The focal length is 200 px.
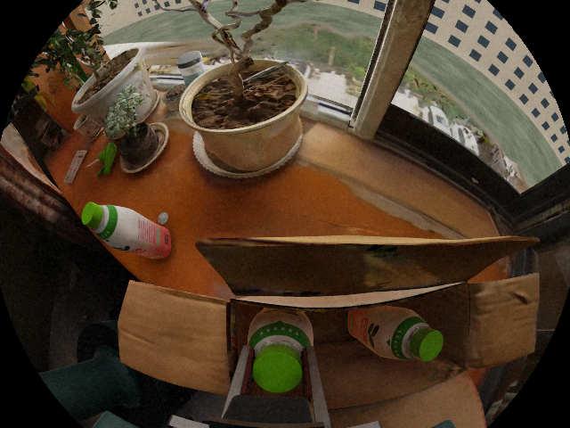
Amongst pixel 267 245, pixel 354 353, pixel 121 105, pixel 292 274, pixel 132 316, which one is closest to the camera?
pixel 267 245

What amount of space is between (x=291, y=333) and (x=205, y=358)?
0.067 m

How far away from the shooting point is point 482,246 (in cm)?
6.2

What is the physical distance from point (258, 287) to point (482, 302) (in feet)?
0.644

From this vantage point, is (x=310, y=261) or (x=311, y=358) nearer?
(x=310, y=261)

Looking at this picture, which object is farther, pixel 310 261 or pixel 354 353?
pixel 354 353

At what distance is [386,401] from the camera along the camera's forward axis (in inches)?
3.70

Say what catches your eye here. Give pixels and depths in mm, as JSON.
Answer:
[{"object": "succulent", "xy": [142, 140], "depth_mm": 359}, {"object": "green cap", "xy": [276, 368], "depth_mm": 95}, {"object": "large white pot", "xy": [110, 78], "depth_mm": 316}, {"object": "potted tree", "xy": [261, 118], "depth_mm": 283}]

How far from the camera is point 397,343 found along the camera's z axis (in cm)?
14.7

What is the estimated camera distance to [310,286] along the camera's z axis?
0.108 m

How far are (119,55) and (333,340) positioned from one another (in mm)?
909

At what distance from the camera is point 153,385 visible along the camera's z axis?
0.367 metres

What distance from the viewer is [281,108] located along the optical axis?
0.289 meters

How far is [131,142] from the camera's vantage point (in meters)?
0.377

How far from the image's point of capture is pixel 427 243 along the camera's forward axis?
2.40 inches

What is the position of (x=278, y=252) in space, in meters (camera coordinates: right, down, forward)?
(-0.002, 0.013, 0.068)

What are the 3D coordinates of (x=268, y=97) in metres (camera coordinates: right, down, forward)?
(-0.027, -0.189, 0.291)

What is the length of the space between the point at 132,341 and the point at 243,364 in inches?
3.97
